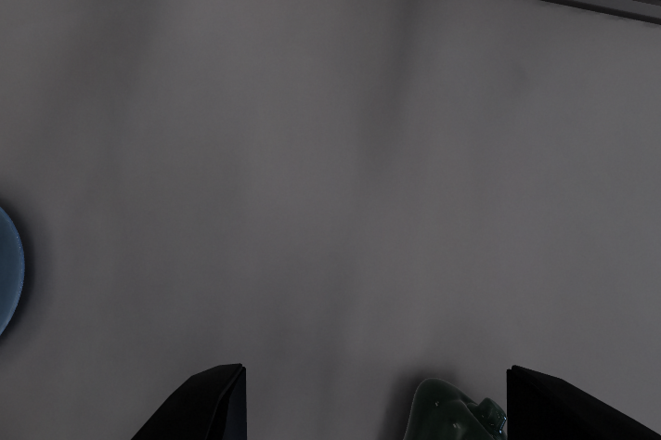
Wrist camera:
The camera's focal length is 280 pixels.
Input: How far away from the fingertips is the point at (x=278, y=429)? Tell me briefly.
Output: Approximately 11 centimetres.
Input: Do you know how far the fingertips are from the point at (x=324, y=186)? Tell me briefly.
Output: About 11 centimetres.
Input: Please say if the point at (x=12, y=408) is on the left or right of the tool. Tell me briefly.
Output: left
Input: how far forward along the gripper's pointing direction is the point at (x=12, y=408) relative to the finger tips
Answer in a sentence.
Output: That'd be 8 centimetres.
